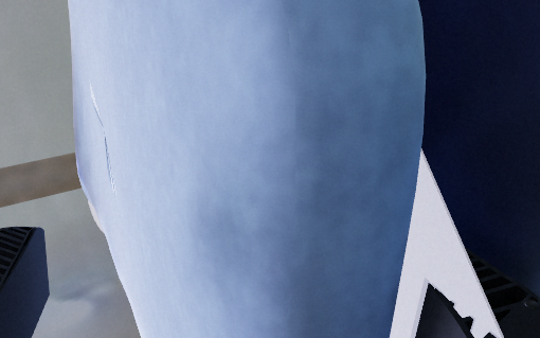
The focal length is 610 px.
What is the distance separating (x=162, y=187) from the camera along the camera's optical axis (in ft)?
0.596

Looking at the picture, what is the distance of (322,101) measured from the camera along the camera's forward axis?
0.399 feet

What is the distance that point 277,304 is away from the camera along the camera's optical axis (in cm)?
14.3

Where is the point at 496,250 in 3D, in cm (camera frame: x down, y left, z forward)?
(2.2, -6.1, 17.7)

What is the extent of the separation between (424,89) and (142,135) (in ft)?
0.307

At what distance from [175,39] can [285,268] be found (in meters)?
0.062

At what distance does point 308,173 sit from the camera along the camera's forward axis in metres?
0.127

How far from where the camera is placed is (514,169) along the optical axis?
171mm

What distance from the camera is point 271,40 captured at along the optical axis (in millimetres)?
121

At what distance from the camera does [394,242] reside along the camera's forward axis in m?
0.145

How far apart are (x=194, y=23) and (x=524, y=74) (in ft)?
0.291

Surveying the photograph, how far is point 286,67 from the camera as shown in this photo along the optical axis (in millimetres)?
121

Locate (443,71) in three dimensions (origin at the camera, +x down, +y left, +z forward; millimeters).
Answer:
(-29, -50, 187)

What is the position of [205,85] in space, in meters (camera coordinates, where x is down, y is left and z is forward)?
(-0.020, 0.015, 0.141)

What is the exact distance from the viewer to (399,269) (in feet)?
0.501
